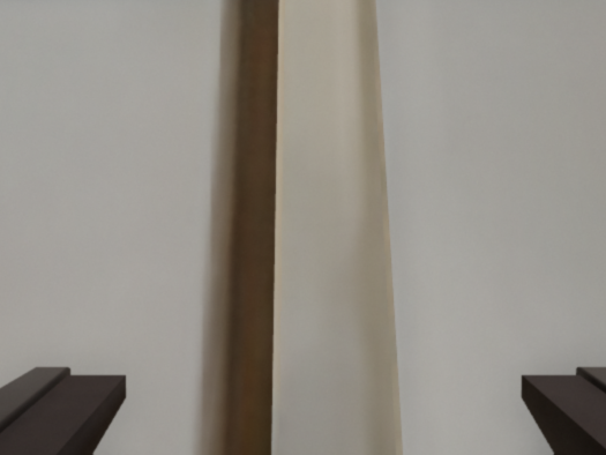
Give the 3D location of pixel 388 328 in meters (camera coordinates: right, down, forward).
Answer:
(0.011, 0.012, 0.088)

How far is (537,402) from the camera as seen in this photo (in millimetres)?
87

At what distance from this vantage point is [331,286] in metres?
0.09

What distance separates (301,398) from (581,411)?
3.1 centimetres

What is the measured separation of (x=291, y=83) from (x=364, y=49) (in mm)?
13

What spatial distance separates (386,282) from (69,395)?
0.04 m

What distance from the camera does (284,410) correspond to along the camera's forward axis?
8.1 cm

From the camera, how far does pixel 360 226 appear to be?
3.66 inches

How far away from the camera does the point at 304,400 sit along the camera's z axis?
8.2 cm

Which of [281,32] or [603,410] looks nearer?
[603,410]

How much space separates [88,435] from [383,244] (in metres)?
0.04

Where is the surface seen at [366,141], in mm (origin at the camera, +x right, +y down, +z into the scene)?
(9, -12, 99)

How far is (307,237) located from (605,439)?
41 mm

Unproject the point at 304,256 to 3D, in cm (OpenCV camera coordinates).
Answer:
(0.0, 0.4, 9.0)

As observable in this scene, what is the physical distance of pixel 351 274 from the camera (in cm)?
9.0

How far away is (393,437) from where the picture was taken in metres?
0.08

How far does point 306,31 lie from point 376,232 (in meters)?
0.03

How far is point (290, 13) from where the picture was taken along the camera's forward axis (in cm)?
10.6

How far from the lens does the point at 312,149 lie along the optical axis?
0.10 meters
